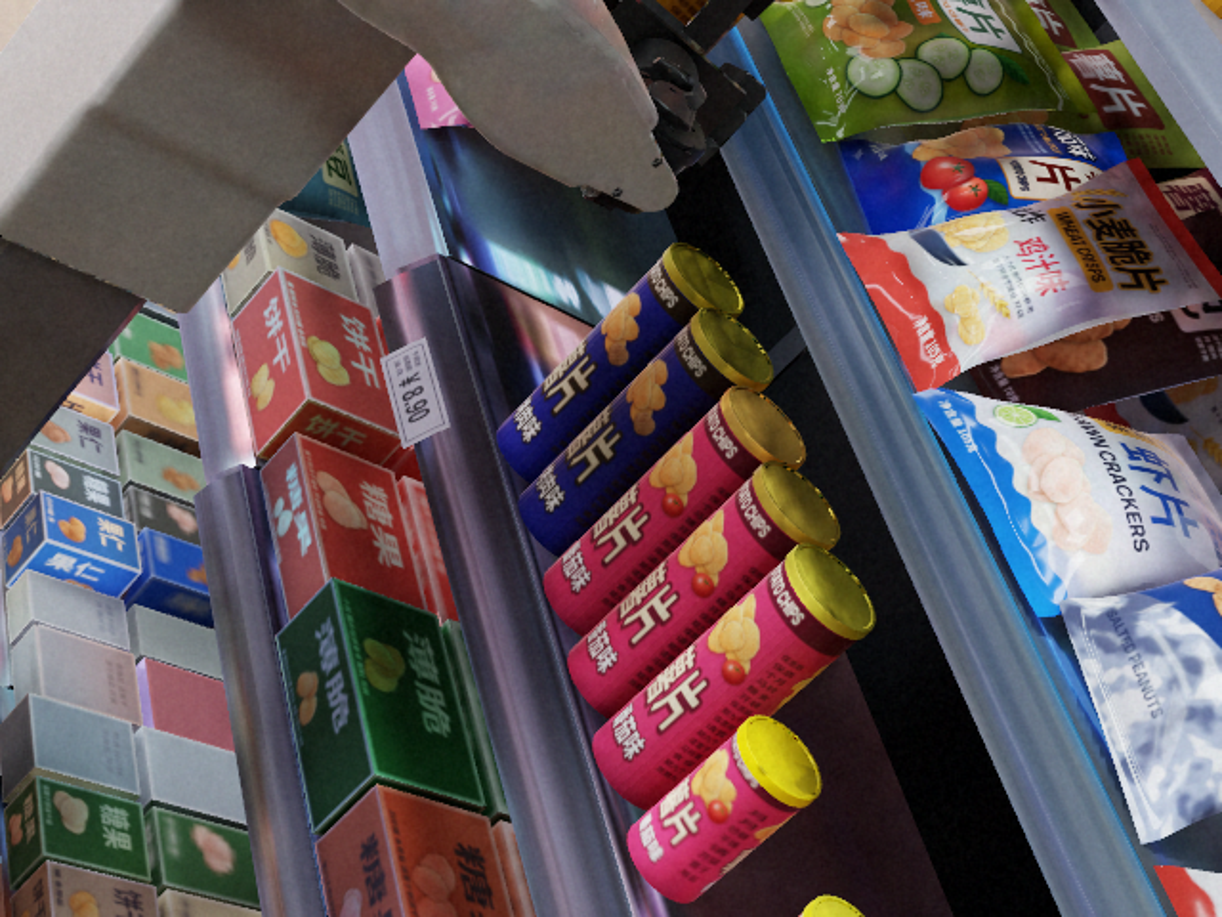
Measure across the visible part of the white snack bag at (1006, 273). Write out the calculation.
True size ≈ 21.2 cm
Opposite edges: (880, 313), (1179, 219)
Apparent size = √((1179 - 880)² + (313 - 219)²) = 313 px
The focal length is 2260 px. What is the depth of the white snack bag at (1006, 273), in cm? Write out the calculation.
Depth = focal length × true size / apparent size = 2260 × 21.2 / 313 = 153.1 cm
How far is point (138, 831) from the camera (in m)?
2.044
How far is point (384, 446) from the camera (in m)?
2.054
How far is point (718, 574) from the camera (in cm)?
151.2
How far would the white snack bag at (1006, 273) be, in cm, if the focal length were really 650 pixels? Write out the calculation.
Depth = focal length × true size / apparent size = 650 × 21.2 / 313 = 44.0 cm
